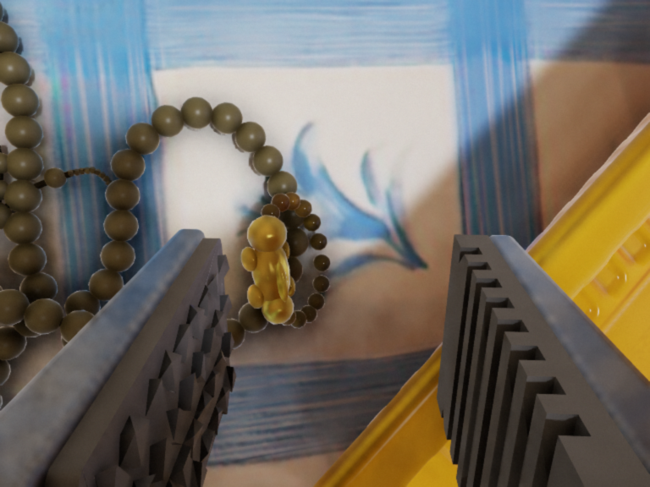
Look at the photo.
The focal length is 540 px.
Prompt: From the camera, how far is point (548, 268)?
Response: 0.101m.

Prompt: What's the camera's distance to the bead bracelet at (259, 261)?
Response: 0.139m.

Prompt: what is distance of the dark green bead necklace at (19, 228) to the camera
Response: 0.135m.

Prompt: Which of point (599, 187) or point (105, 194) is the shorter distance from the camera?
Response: Point (599, 187).

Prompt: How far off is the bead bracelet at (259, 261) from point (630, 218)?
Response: 0.085m.

